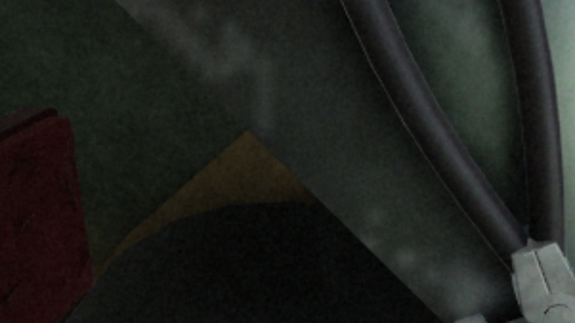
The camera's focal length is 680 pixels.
<question>Please report the distance between the lens and the surface at (x=409, y=249).
[A] 192 mm [B] 276 mm</question>
<answer>A</answer>
<question>Which one is deeper in the image, the surface at (x=344, y=184) or the surface at (x=18, y=255)?
[A] the surface at (x=18, y=255) [B] the surface at (x=344, y=184)</question>
<answer>B</answer>
<question>Compute the depth difference, the surface at (x=272, y=215) minus the surface at (x=319, y=117).
[A] 983 mm [B] 2857 mm [C] 576 mm [D] 1675 mm</question>
<answer>C</answer>
<question>Give me the range from the camera to the surface at (x=352, y=69).
[A] 670 mm [B] 172 mm [C] 339 mm</question>
<answer>B</answer>
<question>So how far away from us is the surface at (x=155, y=18) in this picture?
[A] 322 mm [B] 593 mm [C] 175 mm</question>
<answer>C</answer>
